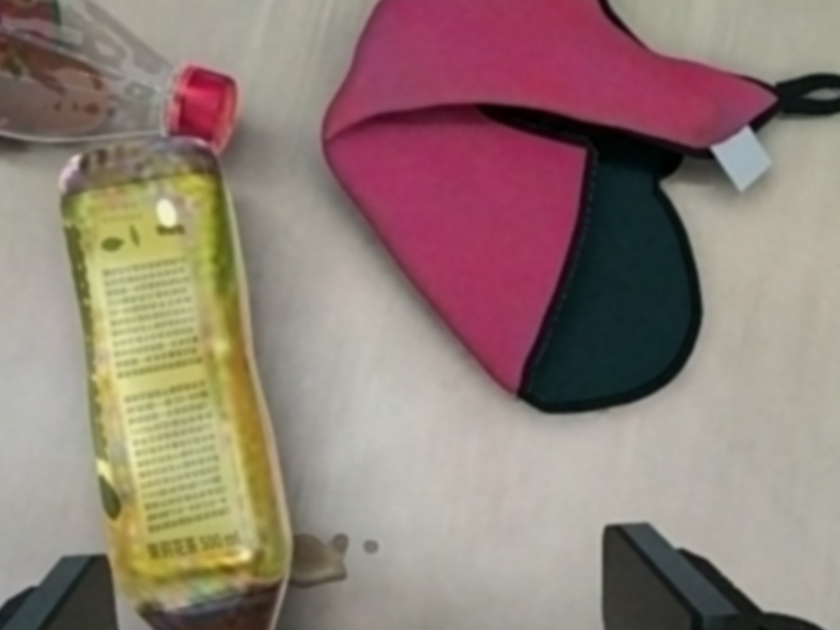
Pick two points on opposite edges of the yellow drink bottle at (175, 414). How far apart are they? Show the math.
Physical size ≈ 5.8 cm
Opposite edges: (91, 429), (264, 400)
Apparent size = √((264 - 91)² + (429 - 400)²) = 175 px
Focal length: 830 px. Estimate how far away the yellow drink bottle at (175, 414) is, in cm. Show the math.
Depth = focal length · physical size / apparent size = 830 · 5.8 / 175 = 27.5 cm
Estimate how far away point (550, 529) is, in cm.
32.8
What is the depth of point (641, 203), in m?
0.347
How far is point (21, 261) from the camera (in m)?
0.342
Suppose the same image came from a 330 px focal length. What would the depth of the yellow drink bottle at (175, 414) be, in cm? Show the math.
Depth = focal length · physical size / apparent size = 330 · 5.8 / 175 = 10.9 cm
